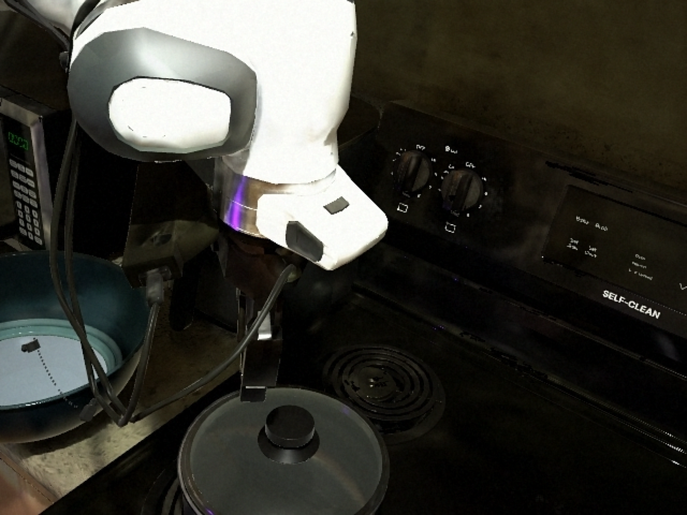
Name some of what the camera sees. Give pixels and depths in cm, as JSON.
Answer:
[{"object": "dark pan", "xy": [188, 508], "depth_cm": 63.2}]

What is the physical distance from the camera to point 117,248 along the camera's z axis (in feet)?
3.803

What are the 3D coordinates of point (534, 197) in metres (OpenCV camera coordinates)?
(0.227, -0.071, 0.864)

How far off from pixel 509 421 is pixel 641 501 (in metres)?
0.168

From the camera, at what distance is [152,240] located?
0.485m

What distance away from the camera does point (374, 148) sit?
0.968 metres

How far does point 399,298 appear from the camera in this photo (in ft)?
3.421

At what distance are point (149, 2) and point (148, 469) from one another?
51.4 centimetres

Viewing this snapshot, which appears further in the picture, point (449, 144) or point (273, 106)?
point (449, 144)

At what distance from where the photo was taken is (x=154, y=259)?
47.1 centimetres

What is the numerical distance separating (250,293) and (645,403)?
56.6 centimetres

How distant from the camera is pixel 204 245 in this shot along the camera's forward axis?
513 millimetres

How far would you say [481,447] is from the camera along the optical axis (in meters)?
0.844

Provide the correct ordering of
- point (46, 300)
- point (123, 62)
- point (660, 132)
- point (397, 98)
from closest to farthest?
point (123, 62)
point (660, 132)
point (46, 300)
point (397, 98)

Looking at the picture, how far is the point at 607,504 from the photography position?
2.595 ft

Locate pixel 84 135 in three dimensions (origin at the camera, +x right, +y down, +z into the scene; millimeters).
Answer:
(-366, -172, 1022)

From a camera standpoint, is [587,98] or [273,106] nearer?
[273,106]

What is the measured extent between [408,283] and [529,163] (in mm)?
255
